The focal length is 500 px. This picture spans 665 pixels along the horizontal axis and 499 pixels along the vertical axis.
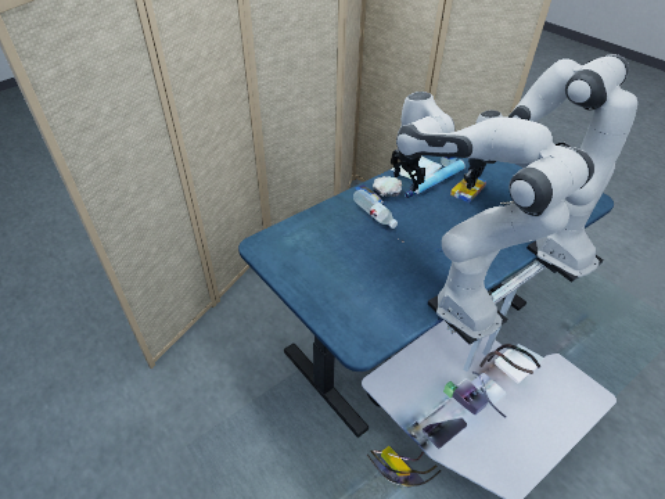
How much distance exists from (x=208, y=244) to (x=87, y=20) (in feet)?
3.907

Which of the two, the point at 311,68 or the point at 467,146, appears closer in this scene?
the point at 467,146

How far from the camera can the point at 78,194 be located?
163.3cm

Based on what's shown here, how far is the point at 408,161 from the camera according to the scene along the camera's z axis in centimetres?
164.3

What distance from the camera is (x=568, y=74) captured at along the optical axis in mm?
1590

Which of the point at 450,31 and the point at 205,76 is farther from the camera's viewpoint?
the point at 450,31

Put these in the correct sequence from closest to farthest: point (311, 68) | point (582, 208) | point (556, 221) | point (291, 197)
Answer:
point (556, 221) < point (582, 208) < point (311, 68) < point (291, 197)

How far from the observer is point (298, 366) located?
2410mm

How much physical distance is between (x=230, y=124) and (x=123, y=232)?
27.08 inches

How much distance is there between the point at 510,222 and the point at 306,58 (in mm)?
1364

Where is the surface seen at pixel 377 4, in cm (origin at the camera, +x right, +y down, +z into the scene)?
(23.0, -126.0, 259.9)

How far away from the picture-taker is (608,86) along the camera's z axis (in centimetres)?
151.1

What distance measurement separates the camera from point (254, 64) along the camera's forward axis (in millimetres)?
2169

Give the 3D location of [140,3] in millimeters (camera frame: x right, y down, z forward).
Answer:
(-615, -790, 1558)

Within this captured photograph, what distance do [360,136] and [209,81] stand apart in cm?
139.2

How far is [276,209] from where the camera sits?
2.811 metres

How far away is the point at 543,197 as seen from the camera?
1178 mm

